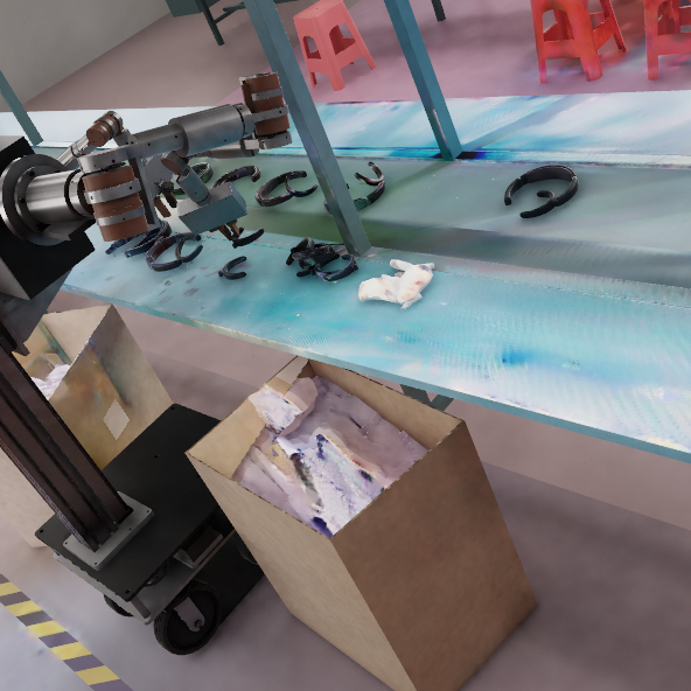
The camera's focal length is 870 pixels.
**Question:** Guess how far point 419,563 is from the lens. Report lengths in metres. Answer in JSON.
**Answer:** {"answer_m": 1.71}

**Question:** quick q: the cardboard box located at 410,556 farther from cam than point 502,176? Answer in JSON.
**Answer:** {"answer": false}

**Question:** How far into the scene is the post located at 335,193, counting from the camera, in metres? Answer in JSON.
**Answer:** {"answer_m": 1.93}

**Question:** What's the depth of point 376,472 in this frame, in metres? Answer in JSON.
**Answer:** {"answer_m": 1.88}

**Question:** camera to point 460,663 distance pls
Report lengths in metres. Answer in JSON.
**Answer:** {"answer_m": 1.89}

